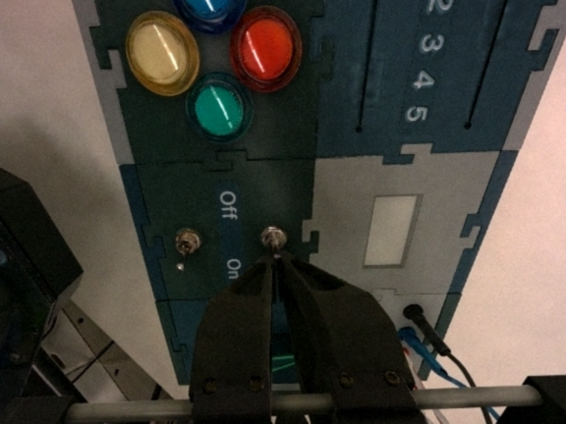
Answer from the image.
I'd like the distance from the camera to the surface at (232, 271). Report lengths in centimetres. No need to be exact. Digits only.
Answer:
16
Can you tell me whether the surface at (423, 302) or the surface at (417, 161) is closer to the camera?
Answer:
surface at (417, 161)
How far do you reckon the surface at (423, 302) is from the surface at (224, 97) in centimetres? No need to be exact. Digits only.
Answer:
19
